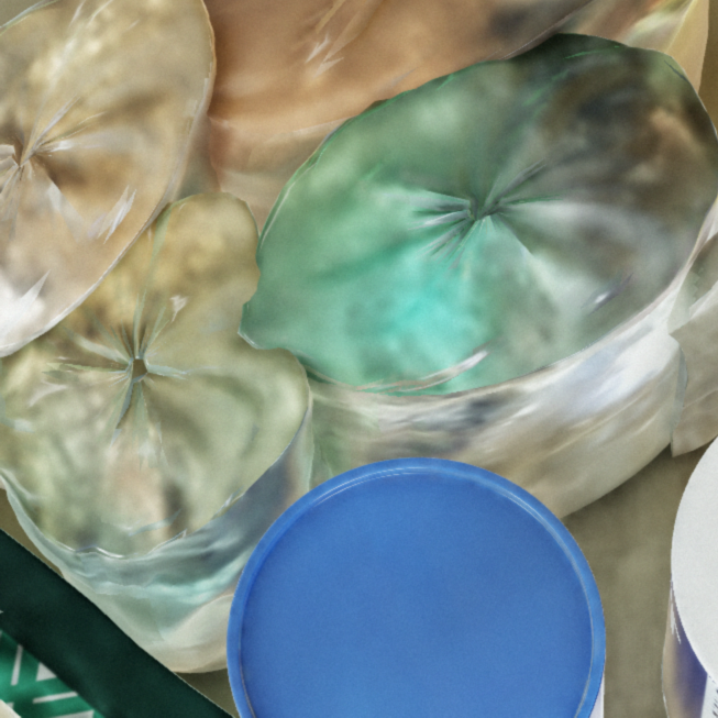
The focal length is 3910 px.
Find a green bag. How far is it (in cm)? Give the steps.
Location: (467, 308)
Endpoints: (269, 212), (675, 302)
Size in pixels = sqrt((675 - 269)^2 + (302 - 212)^2) = 416 px
True size: about 8.7 cm
Distance from the camera = focal length * true size / size in pixels = 3910 * 8.7 / 416 = 81.8 cm
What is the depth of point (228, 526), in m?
0.832
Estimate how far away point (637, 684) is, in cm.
95.9
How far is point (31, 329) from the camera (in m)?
0.835
